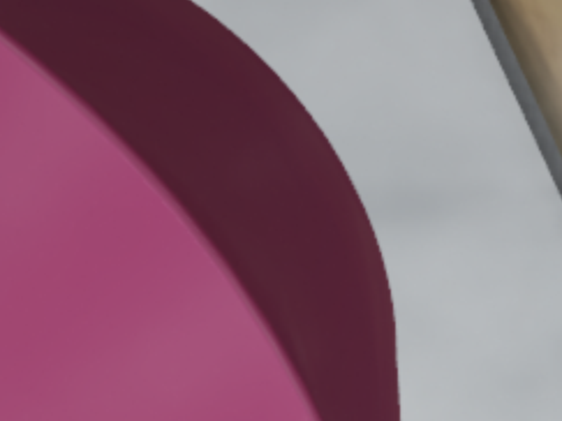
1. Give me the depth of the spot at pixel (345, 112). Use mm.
Approx. 170 mm.
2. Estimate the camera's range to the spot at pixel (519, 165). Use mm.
Approx. 159 mm.
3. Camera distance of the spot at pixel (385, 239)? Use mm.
Approx. 178 mm.
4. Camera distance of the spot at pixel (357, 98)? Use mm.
Approx. 168 mm.
